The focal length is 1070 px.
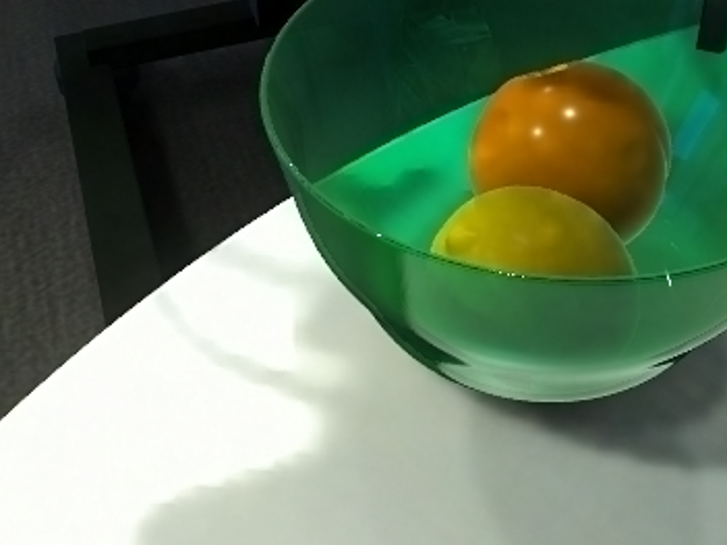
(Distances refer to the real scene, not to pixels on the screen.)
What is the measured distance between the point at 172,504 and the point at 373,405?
2.45 inches

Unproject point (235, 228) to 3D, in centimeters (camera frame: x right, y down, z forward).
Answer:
(-17.4, -5.9, 144.3)

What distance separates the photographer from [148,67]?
1.72 m

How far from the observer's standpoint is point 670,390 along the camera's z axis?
0.31 m

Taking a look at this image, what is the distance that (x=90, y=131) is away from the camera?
57.08 inches

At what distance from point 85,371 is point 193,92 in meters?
1.39

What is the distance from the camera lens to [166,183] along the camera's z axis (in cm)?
151.3

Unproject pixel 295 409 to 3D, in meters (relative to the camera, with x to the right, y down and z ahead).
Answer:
(-0.020, 0.039, 0.308)

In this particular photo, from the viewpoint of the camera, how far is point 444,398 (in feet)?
1.01

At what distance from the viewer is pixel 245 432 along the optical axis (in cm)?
30.3

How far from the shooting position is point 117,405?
311 millimetres

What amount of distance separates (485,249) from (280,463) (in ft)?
0.27

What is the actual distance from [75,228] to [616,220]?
123.7 centimetres

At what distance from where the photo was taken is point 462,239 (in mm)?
271

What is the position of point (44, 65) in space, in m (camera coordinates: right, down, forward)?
(-0.524, -0.340, 1.730)

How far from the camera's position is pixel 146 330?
330 mm
